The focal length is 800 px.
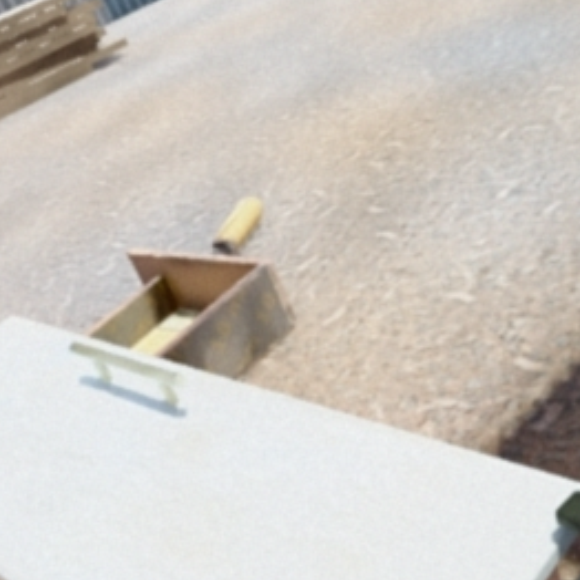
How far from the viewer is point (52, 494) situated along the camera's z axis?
1.923 feet

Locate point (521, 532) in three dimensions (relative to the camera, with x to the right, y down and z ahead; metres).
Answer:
(0.123, 0.128, 0.402)

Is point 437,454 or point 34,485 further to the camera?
point 34,485

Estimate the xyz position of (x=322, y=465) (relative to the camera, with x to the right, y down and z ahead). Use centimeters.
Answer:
(2.0, 11.4, 50.7)

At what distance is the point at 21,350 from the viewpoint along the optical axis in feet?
2.69

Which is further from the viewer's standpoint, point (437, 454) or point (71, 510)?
point (71, 510)

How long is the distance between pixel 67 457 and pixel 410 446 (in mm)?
281

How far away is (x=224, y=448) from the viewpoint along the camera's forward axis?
1.842 ft

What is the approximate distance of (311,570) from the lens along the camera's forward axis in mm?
432

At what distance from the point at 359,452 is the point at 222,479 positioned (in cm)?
9.7

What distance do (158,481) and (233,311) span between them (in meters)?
0.80

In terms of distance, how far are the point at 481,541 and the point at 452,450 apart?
3.11 inches

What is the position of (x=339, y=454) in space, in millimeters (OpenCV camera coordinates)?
(32, 107, 511)

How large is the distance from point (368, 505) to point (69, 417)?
0.31 metres

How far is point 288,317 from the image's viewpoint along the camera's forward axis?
144.9cm

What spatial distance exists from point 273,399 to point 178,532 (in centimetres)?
13.2

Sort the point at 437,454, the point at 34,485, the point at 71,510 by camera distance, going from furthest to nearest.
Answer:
the point at 34,485 → the point at 71,510 → the point at 437,454

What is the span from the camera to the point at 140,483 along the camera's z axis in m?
0.56

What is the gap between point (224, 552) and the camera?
46.9cm

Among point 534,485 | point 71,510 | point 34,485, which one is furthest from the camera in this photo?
point 34,485

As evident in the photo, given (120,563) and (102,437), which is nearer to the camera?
(120,563)

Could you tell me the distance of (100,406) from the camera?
67.3 cm

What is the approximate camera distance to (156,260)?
161.3 centimetres
